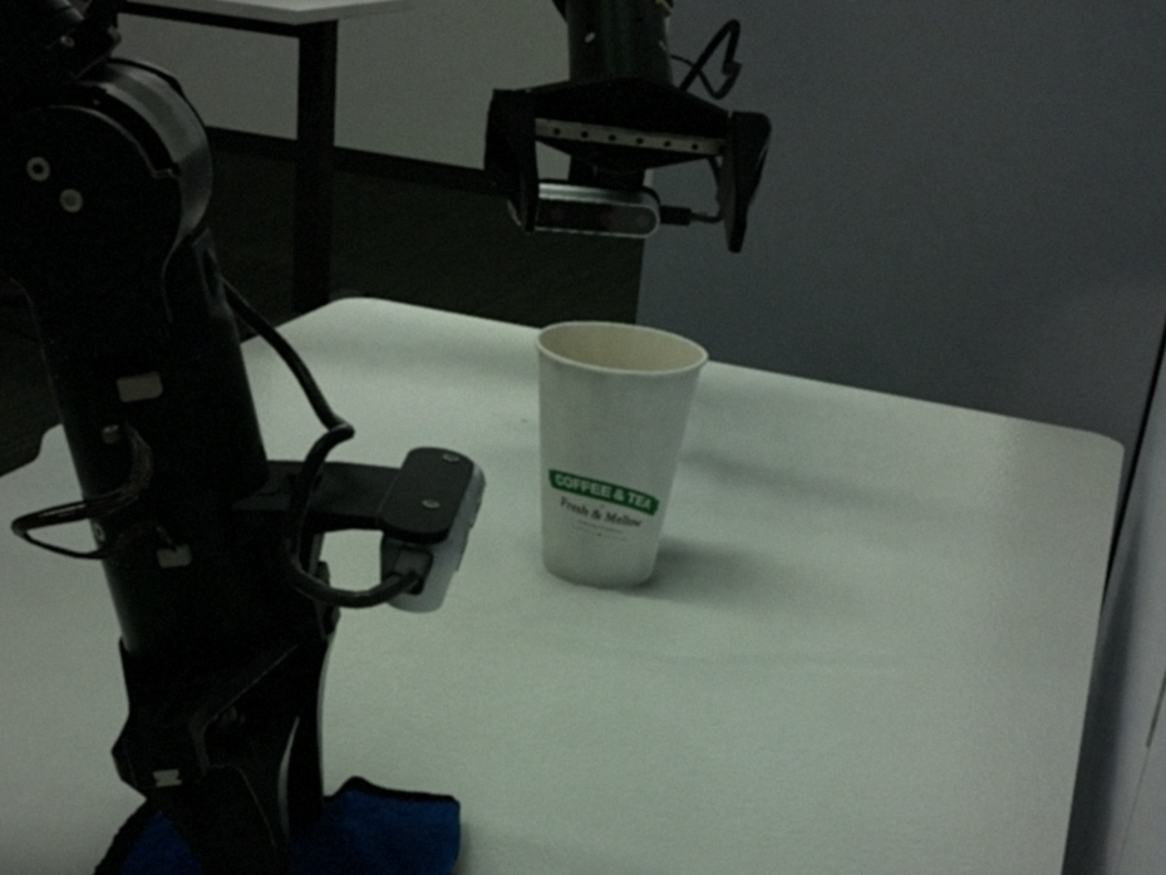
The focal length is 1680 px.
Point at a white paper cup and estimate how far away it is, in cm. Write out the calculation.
Location: (608, 465)
Opposite edges: (620, 324), (620, 587)
Size in the image = 587 - 324 = 263 px
True size ~ 13.6 cm
Depth = focal length * true size / size in the image = 1680 * 13.6 / 263 = 86.9 cm
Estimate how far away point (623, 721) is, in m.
0.72
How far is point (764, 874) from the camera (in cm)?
61.9
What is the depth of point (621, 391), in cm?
78.8
